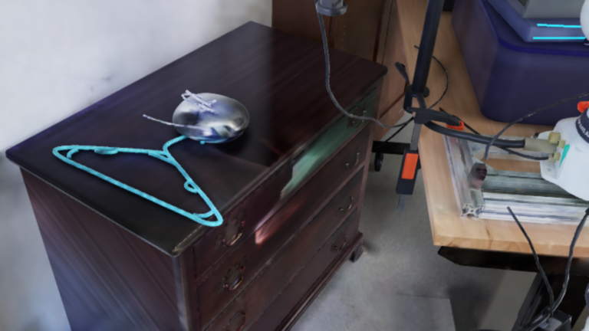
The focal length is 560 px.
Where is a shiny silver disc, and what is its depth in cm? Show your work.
Location: (200, 124)
Edge pixels: (174, 110), (247, 125)
Apparent size = √((247 - 174)² + (125 - 110)²) = 75 px
Real size ≈ 16.5 cm
Distance from the camera = focal length · real size / apparent size = 560 · 16.5 / 75 = 123.2 cm
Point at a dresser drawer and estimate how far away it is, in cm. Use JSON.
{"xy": [214, 289], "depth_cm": 119.5}
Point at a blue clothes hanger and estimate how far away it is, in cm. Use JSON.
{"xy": [194, 217], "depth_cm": 104.3}
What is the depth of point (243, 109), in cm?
126.8
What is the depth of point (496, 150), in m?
1.225
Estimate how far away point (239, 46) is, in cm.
161.6
